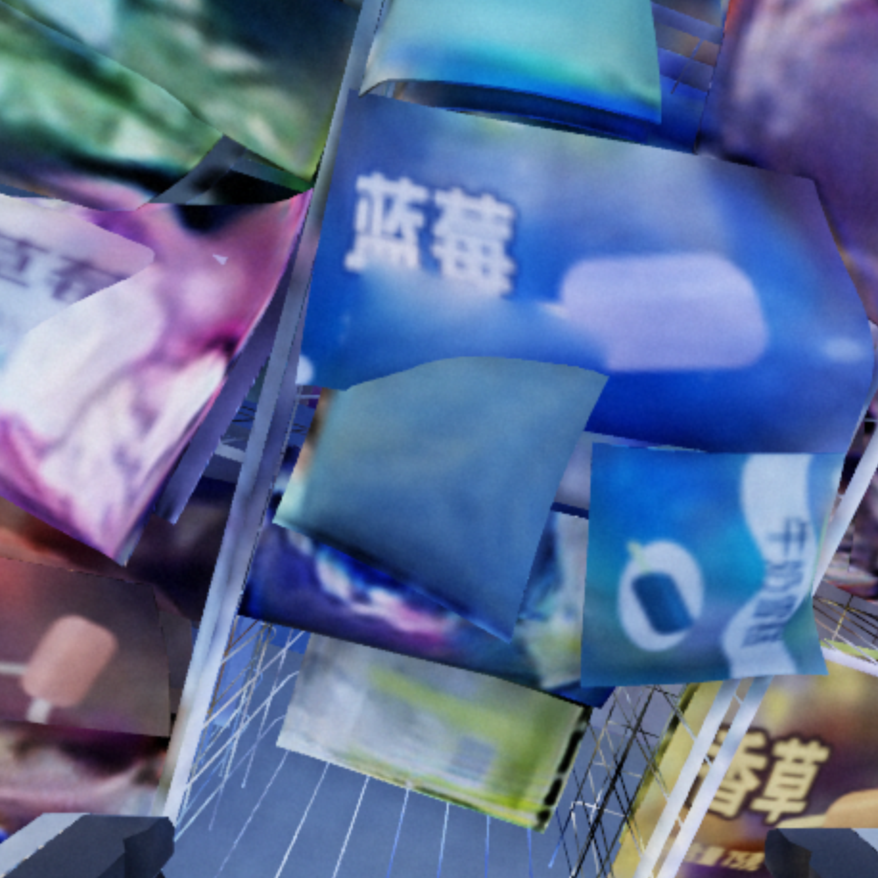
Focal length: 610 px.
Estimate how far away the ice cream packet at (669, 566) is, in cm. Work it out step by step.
Physical size ≈ 6.6 cm
Edge pixels: (587, 563), (814, 573)
Size in pixels = √((814 - 587)² + (573 - 563)²) = 227 px
Depth = focal length × physical size / size in pixels = 610 × 6.6 / 227 = 17.7 cm
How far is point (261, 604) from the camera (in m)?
0.211
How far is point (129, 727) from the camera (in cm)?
22.5
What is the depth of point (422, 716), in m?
0.325
